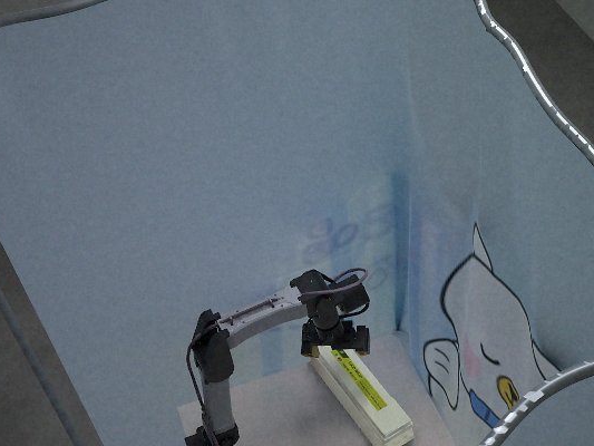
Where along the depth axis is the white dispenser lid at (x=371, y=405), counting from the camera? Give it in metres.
Approximately 2.37 m.
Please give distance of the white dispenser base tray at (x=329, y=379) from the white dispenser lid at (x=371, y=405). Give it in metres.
Approximately 0.15 m.
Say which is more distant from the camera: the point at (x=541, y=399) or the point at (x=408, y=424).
The point at (x=408, y=424).
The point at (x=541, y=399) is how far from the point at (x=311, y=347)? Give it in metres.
Approximately 1.24 m.
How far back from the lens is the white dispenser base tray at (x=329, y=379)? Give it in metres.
Approximately 2.49 m.
